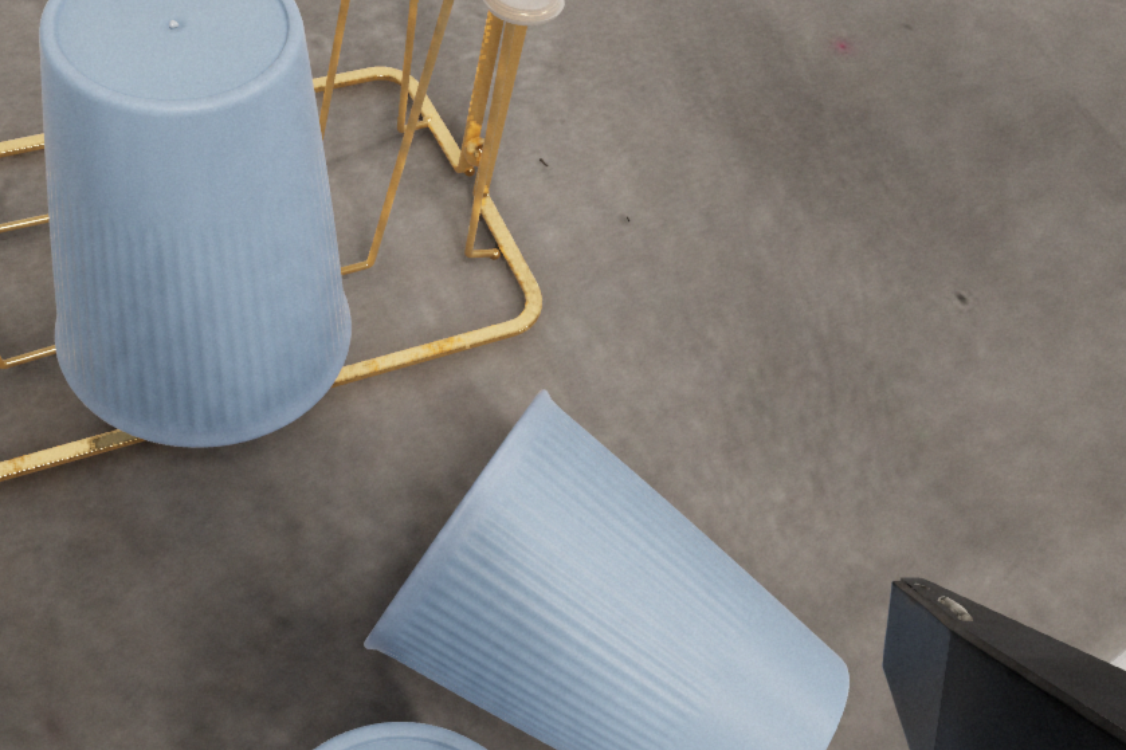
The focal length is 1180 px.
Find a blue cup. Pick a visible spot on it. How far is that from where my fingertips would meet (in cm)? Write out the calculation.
Where the fingertips would meet: at (443, 644), depth ≈ 11.0 cm
Blue cup: at (677, 703), depth ≈ 28.3 cm
Forward = object depth − fingertip depth = 28.3 − 11.0 = 17.3 cm
Right of the fingertips ≈ 5.5 cm
Down from the fingertips ≈ 5.0 cm
Total distance = √(forward² + right² + down²) = √(17.3² + 5.5² + 5.0²) = 18.8 cm
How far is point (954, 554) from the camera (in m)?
0.39
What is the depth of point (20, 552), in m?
0.34
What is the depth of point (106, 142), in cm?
25.0
